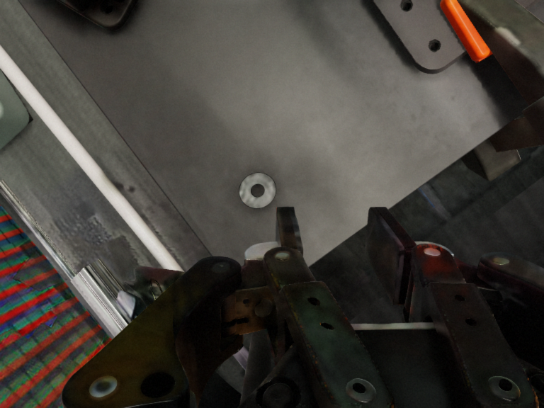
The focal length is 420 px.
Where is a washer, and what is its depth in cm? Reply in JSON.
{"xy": [254, 178], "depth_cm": 23.1}
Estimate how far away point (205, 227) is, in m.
0.236
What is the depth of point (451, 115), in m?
0.232
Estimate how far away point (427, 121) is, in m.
0.232
